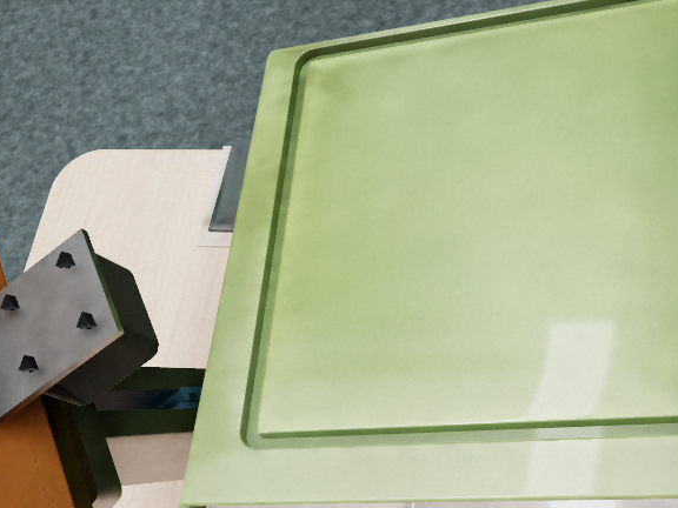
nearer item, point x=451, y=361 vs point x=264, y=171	point x=451, y=361
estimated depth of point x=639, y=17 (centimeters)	26
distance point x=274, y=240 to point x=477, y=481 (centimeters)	8
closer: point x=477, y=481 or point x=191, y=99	point x=477, y=481
